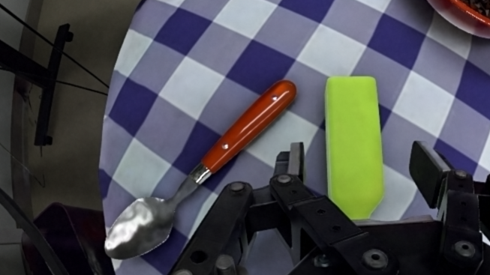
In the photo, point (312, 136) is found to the left of the gripper.
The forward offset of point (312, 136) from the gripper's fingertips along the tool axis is 5 cm.
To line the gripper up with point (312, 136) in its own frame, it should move 2 cm left and 1 cm down.
